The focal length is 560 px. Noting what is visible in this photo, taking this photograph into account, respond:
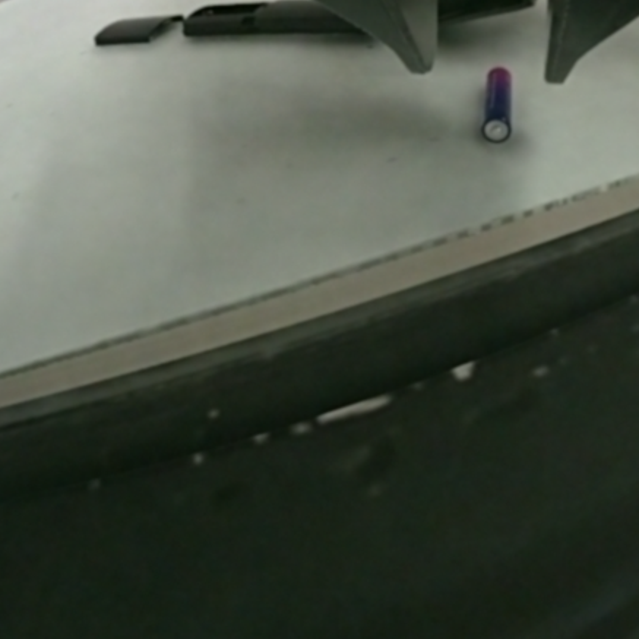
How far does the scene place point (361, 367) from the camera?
14.6cm

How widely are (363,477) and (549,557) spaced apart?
37 mm

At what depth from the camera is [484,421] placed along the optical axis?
0.106 metres

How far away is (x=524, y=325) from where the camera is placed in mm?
144

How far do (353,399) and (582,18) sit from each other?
0.346 ft

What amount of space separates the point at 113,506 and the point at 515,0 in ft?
0.730

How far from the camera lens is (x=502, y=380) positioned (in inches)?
4.39

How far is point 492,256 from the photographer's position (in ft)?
0.505

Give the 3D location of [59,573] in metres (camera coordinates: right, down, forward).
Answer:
(-0.054, 0.052, 0.100)

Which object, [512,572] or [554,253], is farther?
[554,253]

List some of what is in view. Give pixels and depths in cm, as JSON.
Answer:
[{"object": "black remote control", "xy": [222, 25], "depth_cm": 28.4}]

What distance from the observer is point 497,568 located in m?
0.087

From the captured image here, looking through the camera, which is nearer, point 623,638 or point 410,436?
point 623,638

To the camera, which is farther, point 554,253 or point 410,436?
point 554,253

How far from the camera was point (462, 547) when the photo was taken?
91mm

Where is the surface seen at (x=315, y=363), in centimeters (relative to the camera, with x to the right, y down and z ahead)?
(-0.1, 1.2, 15.0)

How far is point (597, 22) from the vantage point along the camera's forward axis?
0.327 feet

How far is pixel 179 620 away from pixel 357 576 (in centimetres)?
3.3
